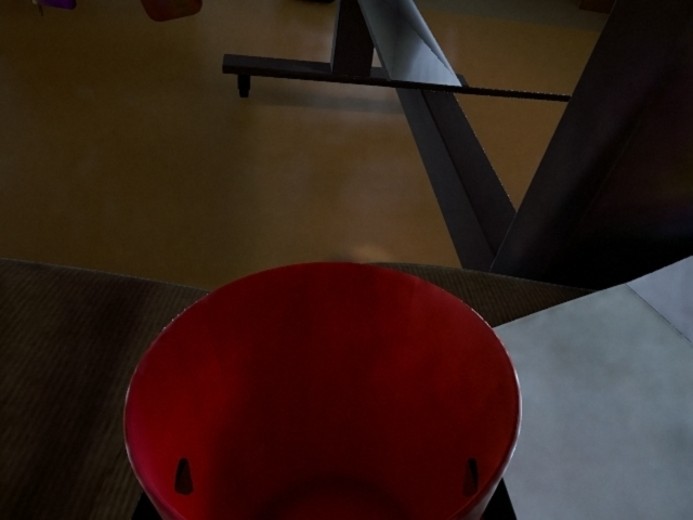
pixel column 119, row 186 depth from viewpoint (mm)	1036
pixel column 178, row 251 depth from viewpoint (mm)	927
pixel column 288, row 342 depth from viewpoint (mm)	148
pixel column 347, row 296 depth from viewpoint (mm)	143
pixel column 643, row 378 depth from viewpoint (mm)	235
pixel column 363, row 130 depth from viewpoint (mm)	1331
